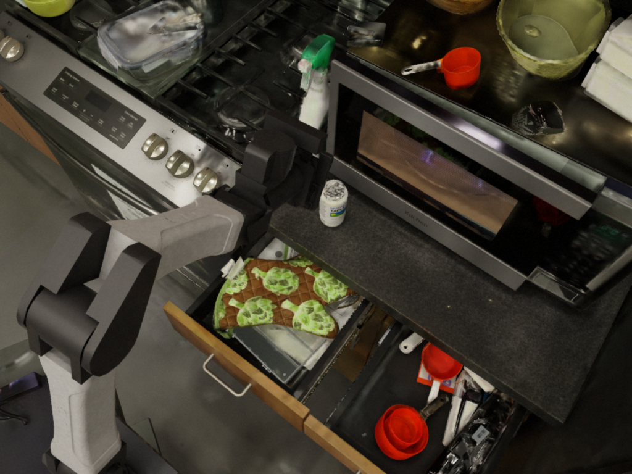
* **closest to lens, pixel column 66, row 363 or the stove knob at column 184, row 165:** pixel column 66, row 363
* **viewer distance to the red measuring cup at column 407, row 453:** 95.2 cm
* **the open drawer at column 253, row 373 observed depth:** 94.9 cm
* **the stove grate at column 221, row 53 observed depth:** 114.0 cm
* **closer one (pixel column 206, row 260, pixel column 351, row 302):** pixel column 351, row 302
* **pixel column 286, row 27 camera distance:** 128.2 cm
